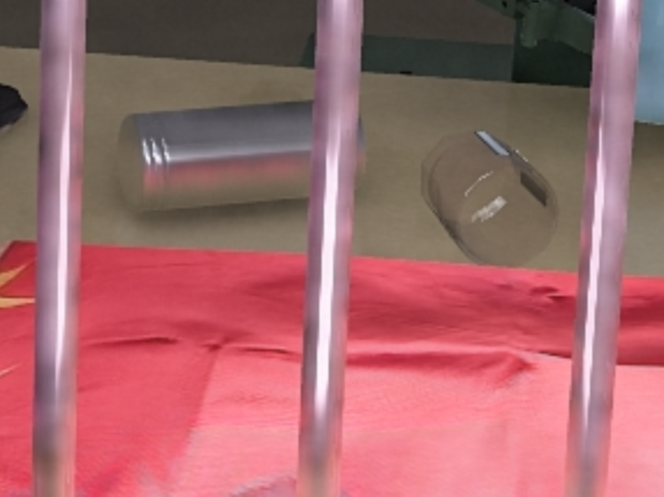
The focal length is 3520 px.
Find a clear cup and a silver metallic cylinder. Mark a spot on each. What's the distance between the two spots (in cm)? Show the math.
Clear cup: pixel (498, 232), depth: about 226.0 cm
Silver metallic cylinder: pixel (172, 160), depth: about 224.8 cm
Offset across the image: about 21.3 cm
Depth offset = 226.0 - 224.8 = 1.2 cm
Straight-line distance = sqrt(offset across the image^2 + depth offset^2) = sqrt(21.3^2 + 1.2^2) = 21.3 cm
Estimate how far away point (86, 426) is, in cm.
190.5
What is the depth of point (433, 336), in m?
2.020
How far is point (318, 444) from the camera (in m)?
1.733
